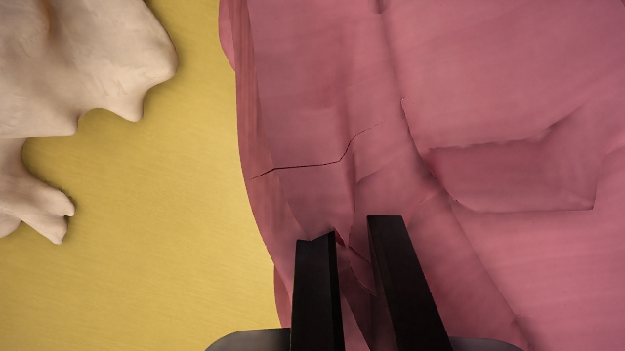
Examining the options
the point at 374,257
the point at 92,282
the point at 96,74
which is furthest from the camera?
the point at 92,282

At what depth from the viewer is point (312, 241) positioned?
0.07 meters

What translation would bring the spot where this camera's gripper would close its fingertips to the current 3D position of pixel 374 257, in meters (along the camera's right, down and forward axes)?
(0.003, -0.003, -0.015)

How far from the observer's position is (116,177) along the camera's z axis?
0.34 m

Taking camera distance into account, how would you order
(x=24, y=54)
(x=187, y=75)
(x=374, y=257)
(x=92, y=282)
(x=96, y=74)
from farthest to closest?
(x=92, y=282), (x=187, y=75), (x=96, y=74), (x=24, y=54), (x=374, y=257)

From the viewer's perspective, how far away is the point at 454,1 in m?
0.08

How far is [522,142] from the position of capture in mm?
76

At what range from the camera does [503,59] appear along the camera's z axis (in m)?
0.08

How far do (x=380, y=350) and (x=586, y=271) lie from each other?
1.94 inches

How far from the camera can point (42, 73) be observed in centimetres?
24.1

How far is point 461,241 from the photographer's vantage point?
89 mm

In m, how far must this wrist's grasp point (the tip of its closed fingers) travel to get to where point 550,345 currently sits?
0.05

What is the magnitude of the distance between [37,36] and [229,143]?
5.61 inches

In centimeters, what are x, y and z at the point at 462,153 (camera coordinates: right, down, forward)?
(3.0, -0.4, 7.9)

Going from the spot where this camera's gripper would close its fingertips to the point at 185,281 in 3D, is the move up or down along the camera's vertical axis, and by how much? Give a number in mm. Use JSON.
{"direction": "down", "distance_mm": 87}

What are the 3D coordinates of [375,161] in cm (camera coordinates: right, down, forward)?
(1.3, -0.3, 8.4)

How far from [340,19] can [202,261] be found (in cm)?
33.9

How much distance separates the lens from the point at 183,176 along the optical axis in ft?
1.11

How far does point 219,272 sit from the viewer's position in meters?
0.39

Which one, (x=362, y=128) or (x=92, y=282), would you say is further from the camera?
(x=92, y=282)

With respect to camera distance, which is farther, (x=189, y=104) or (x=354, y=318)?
(x=189, y=104)

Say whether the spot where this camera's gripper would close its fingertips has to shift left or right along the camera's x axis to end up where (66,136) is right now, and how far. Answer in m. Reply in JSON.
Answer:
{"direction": "left", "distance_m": 0.207}

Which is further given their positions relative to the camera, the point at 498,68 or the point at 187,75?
the point at 187,75

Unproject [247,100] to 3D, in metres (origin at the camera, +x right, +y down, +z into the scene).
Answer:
(-0.011, -0.013, 0.070)

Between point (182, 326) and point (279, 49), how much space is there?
412mm

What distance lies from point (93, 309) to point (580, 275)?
0.45 m

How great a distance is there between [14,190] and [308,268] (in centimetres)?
35.0
